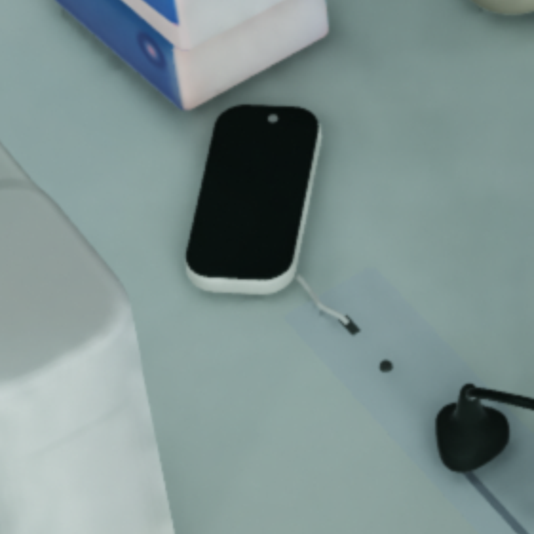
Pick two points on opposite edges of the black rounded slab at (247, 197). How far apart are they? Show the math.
True size ≈ 6.1 cm
Opposite edges: (199, 188), (307, 209)
Size in pixels = sqrt((307 - 199)^2 + (209 - 188)^2) = 110 px
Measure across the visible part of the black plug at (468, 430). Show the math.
True size ≈ 3.7 cm
Opposite edges: (440, 459), (491, 408)
Size in pixels = sqrt((491 - 440)^2 + (459 - 408)^2) = 72 px
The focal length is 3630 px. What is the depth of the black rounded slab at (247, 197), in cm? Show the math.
Distance = focal length * true size / size in pixels = 3630 * 6.1 / 110 = 201.3 cm
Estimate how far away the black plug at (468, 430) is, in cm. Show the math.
Distance = focal length * true size / size in pixels = 3630 * 3.7 / 72 = 186.5 cm
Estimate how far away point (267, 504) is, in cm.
183.1
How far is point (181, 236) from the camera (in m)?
1.960
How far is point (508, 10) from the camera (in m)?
2.027
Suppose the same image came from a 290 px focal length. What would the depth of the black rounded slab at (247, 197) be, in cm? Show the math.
Distance = focal length * true size / size in pixels = 290 * 6.1 / 110 = 16.1 cm
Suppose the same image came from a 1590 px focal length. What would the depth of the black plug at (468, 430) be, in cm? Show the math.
Distance = focal length * true size / size in pixels = 1590 * 3.7 / 72 = 81.7 cm
